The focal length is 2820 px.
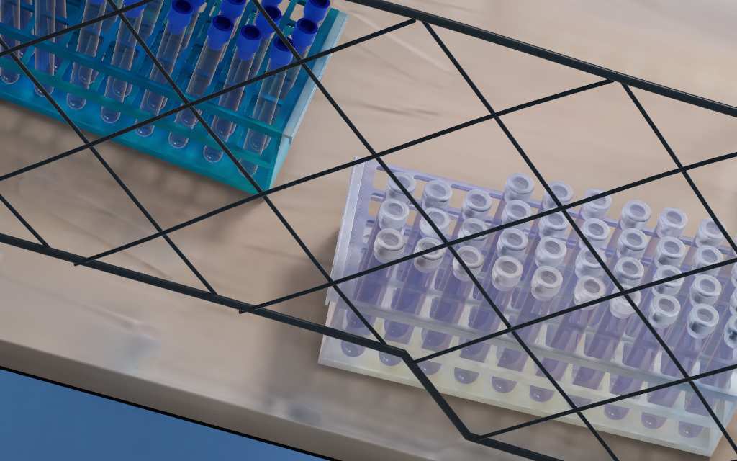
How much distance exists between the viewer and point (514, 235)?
1.584 metres

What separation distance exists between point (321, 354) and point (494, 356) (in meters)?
0.100

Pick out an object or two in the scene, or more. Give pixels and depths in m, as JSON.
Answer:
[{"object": "white capped tube", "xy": [694, 336], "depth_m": 1.578}, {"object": "blue capped tube", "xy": [185, 11], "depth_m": 1.636}]

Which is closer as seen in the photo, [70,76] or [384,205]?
[384,205]

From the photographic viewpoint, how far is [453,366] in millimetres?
1652

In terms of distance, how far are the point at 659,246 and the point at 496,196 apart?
0.116 m

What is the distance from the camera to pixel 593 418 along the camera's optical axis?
1648mm

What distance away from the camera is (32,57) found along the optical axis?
173.8 cm

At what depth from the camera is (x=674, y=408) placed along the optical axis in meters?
1.628

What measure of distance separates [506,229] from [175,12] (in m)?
0.233

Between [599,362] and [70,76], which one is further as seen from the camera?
[70,76]

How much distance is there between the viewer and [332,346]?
164.3cm

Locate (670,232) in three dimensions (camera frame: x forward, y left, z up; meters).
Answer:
(1.613, -0.173, -0.001)

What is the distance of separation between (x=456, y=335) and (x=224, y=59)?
23.0 centimetres

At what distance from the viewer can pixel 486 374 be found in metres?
1.622

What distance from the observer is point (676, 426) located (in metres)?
1.658

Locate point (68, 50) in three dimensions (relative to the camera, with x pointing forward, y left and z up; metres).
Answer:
(1.667, 0.177, 0.106)
